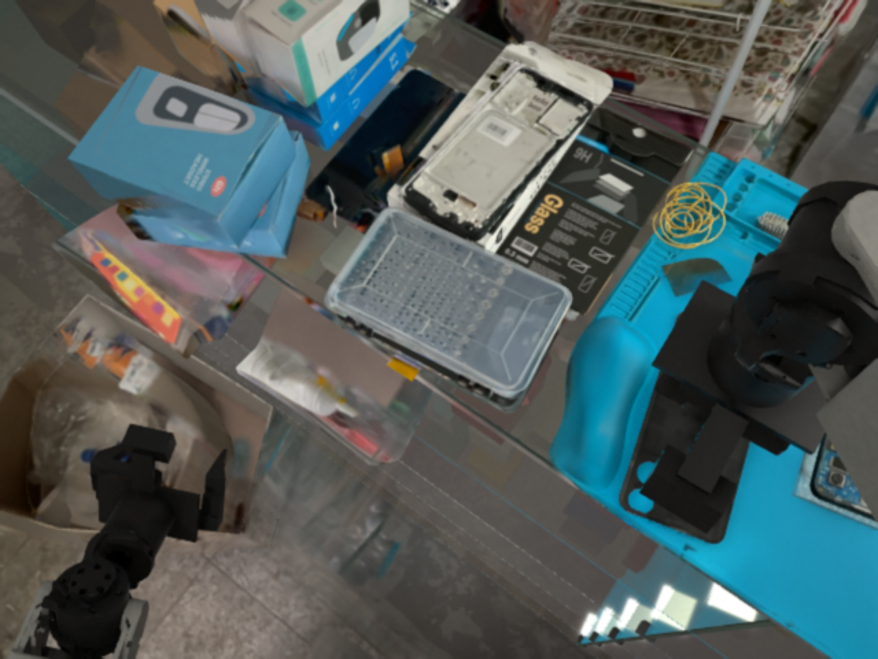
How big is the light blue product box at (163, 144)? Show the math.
Real size ≈ 14.5 cm
Endpoints: (97, 119), (277, 189)
Size in the image = √((277 − 97)² + (189 − 119)²) = 193 px
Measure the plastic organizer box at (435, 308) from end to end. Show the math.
Real size ≈ 16.6 cm
Endpoints: (344, 265), (544, 360)
Size in the image = √((544 − 344)² + (360 − 265)²) = 221 px
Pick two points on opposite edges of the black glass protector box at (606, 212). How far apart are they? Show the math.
Real size ≈ 9.2 cm
Endpoints: (548, 174), (639, 233)
Size in the image = √((639 − 548)² + (233 − 174)²) = 108 px
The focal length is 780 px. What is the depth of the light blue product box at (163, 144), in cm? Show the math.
Distance from the camera = focal length × real size / size in the image = 780 × 14.5 / 193 = 58.6 cm
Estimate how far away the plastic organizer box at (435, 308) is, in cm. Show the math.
Distance from the camera = focal length × real size / size in the image = 780 × 16.6 / 221 = 58.6 cm
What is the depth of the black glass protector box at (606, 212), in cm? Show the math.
Distance from the camera = focal length × real size / size in the image = 780 × 9.2 / 108 = 66.4 cm
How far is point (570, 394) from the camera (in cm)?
58.4
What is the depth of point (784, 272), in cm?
32.7
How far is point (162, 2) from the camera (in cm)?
68.8
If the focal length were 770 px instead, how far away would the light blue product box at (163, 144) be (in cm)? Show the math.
Distance from the camera = focal length × real size / size in the image = 770 × 14.5 / 193 = 57.8 cm
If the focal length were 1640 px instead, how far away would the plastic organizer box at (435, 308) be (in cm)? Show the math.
Distance from the camera = focal length × real size / size in the image = 1640 × 16.6 / 221 = 123.2 cm
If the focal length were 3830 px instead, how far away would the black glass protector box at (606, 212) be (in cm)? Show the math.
Distance from the camera = focal length × real size / size in the image = 3830 × 9.2 / 108 = 326.3 cm
